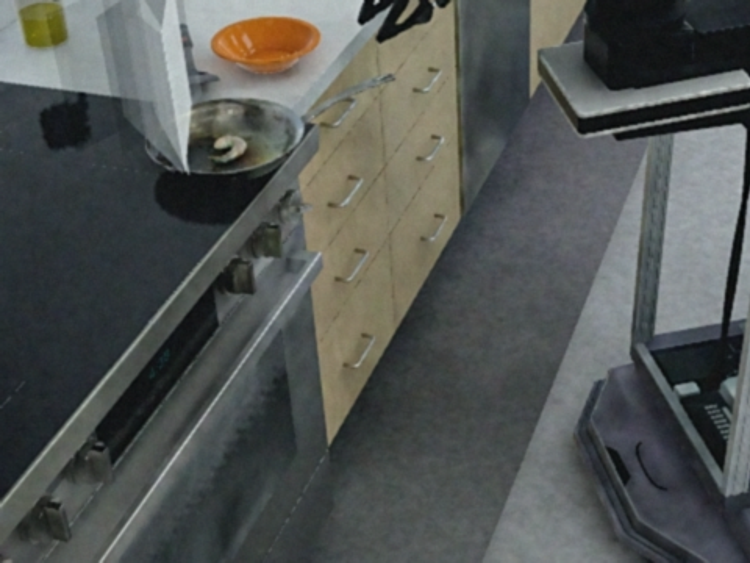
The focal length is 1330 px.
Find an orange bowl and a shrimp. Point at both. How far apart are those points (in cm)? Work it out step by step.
Orange bowl: pixel (242, 39), depth ~ 213.9 cm
Shrimp: pixel (236, 150), depth ~ 185.1 cm
Offset in the image plane ~ 21.2 cm
Depth offset = 213.9 - 185.1 = 28.8 cm
Total distance = sqrt(offset in the image plane**2 + depth offset**2) = sqrt(21.2**2 + 28.8**2) = 35.8 cm
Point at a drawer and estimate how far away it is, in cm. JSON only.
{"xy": [327, 297], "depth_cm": 233.1}
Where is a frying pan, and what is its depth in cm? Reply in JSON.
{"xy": [269, 147], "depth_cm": 187.9}
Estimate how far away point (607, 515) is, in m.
2.448
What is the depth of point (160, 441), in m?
1.698
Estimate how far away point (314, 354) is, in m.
2.184
